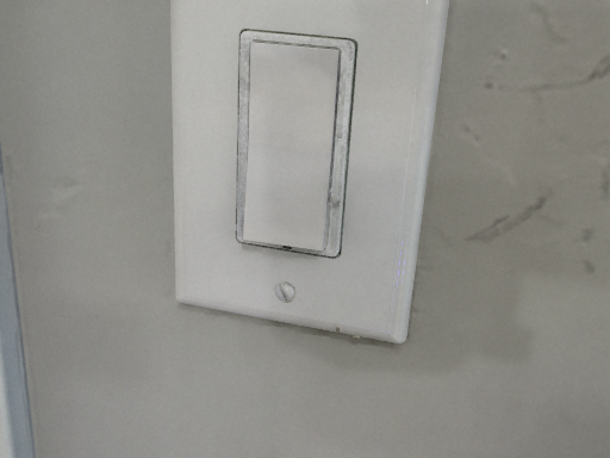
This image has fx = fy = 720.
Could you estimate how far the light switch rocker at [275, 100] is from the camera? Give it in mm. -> 209 millimeters
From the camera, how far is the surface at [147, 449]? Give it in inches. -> 11.2 inches
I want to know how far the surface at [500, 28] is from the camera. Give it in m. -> 0.194 meters
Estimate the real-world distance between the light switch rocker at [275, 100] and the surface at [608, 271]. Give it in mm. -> 109 millimeters
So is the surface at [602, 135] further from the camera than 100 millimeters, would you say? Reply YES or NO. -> YES
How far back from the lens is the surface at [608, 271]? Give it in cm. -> 21.1 centimeters
